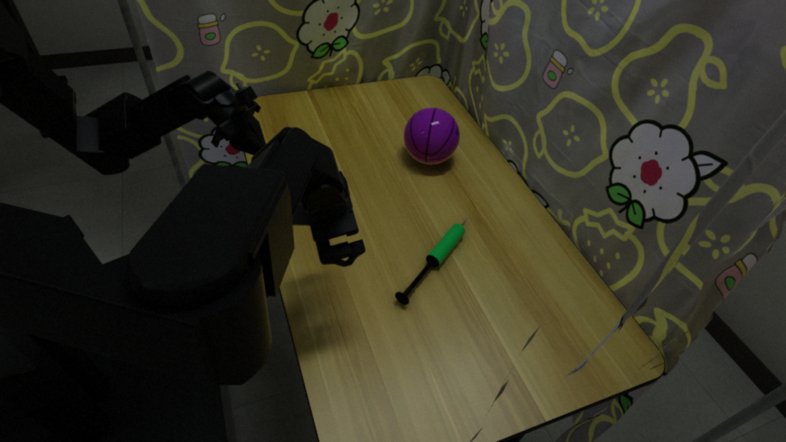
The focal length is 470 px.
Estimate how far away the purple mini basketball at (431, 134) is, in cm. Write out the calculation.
Real size: about 12.8 cm
Edge pixels: (431, 107), (431, 164)
Size in pixels = 164 - 107 = 57 px
Depth = focal length * real size / size in pixels = 470 * 12.8 / 57 = 105.5 cm
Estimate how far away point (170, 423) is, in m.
1.160
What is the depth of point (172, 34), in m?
1.113
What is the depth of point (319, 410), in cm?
72.3
